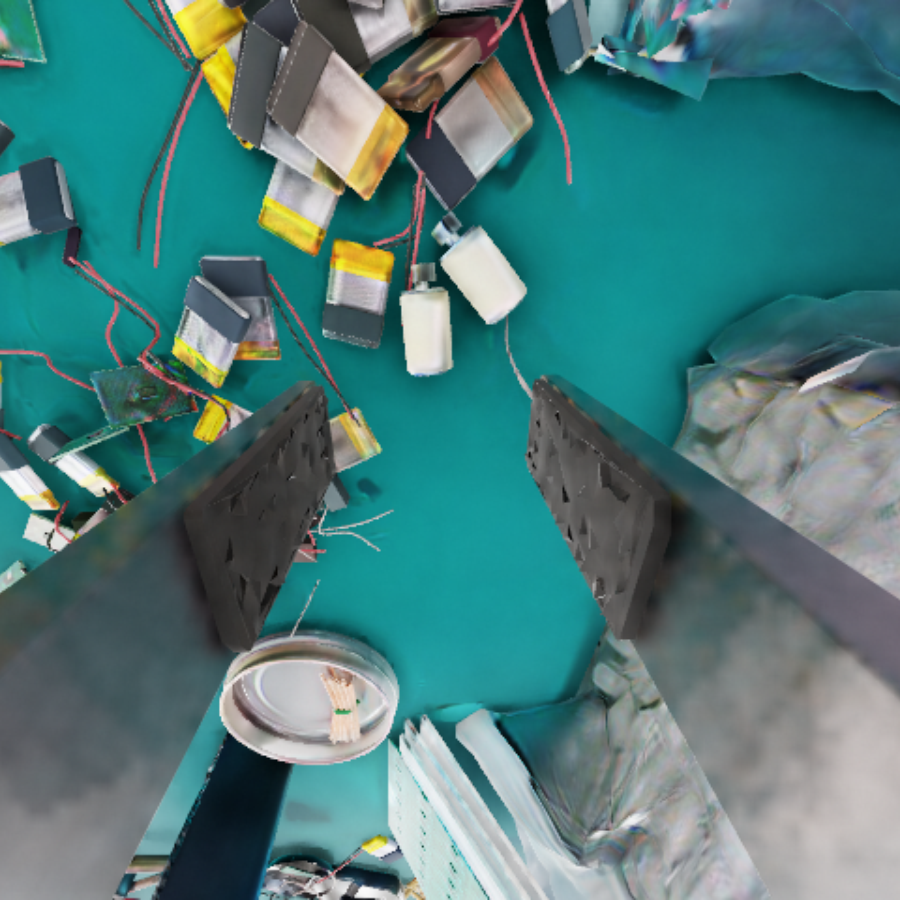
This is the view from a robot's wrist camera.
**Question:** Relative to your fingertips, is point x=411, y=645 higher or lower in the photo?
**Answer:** lower

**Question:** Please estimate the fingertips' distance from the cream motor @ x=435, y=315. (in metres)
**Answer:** 0.043

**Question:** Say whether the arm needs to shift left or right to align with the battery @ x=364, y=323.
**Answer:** left

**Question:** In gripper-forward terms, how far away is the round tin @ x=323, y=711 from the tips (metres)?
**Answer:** 0.050

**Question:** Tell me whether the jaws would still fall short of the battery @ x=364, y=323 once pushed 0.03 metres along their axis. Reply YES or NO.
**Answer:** YES

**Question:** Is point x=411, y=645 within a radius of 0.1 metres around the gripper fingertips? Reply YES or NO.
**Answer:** NO

